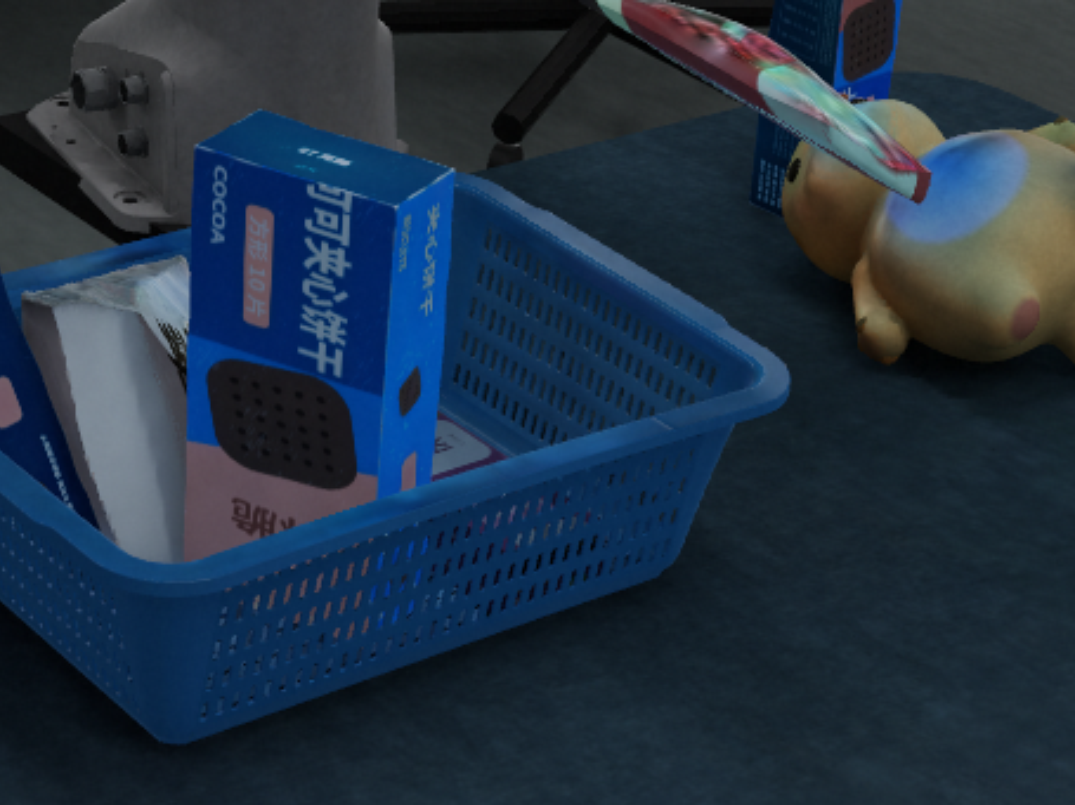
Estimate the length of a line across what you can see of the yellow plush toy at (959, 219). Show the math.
True size ≈ 11.3 cm
Edges: (950, 356), (965, 134)
Size in pixels = √((965 − 950)² + (356 − 134)²) = 223 px
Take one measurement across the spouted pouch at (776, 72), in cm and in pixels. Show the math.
True size ≈ 2.7 cm
Edges: (753, 110), (789, 52)
Size in pixels = √((789 − 753)² + (110 − 52)²) = 68 px
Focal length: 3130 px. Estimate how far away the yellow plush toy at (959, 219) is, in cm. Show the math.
Depth = focal length × true size / size in pixels = 3130 × 11.3 / 223 = 158.6 cm
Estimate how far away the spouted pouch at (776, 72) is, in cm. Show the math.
Depth = focal length × true size / size in pixels = 3130 × 2.7 / 68 = 124.3 cm
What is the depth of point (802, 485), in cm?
149.6
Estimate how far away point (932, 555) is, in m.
1.448
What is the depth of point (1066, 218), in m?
1.563
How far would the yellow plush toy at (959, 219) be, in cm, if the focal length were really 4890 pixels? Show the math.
Depth = focal length × true size / size in pixels = 4890 × 11.3 / 223 = 247.8 cm
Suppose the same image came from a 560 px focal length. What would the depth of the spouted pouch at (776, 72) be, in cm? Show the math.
Depth = focal length × true size / size in pixels = 560 × 2.7 / 68 = 22.2 cm
